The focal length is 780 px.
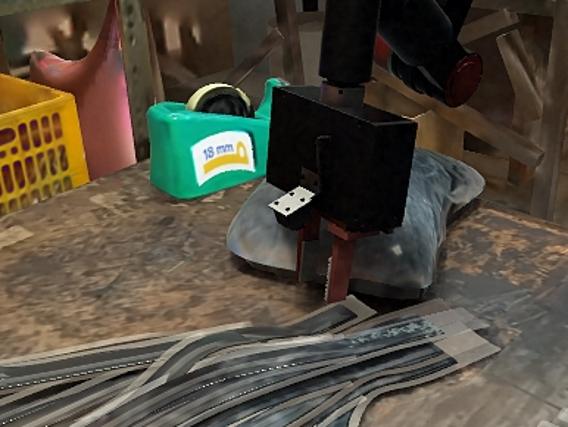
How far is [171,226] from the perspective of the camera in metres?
0.921

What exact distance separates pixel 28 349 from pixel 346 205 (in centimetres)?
32.4

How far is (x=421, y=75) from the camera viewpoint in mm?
836

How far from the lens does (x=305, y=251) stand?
2.300 feet

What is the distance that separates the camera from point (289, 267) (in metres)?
0.772

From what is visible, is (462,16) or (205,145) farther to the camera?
(205,145)

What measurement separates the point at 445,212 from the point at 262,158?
0.912ft

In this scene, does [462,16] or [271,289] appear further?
[462,16]

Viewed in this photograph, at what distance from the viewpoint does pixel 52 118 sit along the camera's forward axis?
42.34 inches

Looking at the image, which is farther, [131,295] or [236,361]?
[131,295]

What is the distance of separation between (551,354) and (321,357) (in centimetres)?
20.5

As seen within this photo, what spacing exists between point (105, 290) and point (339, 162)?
312mm

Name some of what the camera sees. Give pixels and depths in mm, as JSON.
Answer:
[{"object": "long grey strap", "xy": [206, 343], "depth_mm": 661}, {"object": "green tape dispenser", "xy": [206, 167], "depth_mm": 974}]

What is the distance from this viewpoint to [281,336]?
0.678 meters

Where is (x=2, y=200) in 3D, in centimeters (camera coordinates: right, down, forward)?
(-36.7, -1.5, 105.1)

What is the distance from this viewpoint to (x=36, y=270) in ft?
2.780

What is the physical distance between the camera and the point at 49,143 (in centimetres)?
108.2

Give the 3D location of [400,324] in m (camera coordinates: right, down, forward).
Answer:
(0.103, 0.098, 0.679)
